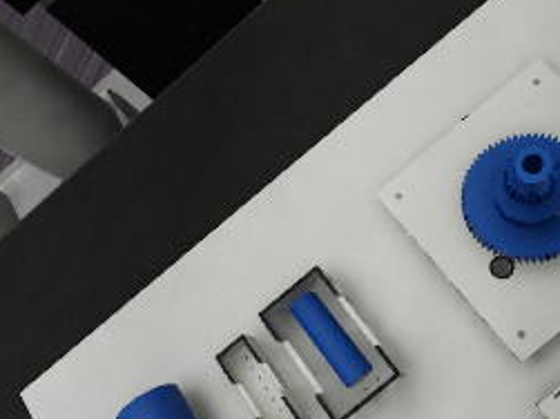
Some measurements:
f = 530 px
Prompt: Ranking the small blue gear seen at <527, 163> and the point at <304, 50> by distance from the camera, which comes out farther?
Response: the point at <304, 50>

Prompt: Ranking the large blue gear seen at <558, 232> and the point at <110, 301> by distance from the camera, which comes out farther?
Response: the point at <110, 301>

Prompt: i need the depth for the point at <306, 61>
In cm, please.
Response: around 32.7cm

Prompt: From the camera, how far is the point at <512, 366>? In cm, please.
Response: around 22.7cm

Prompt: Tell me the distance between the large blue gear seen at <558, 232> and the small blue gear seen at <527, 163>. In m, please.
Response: around 0.037m

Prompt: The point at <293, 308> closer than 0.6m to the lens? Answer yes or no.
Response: yes

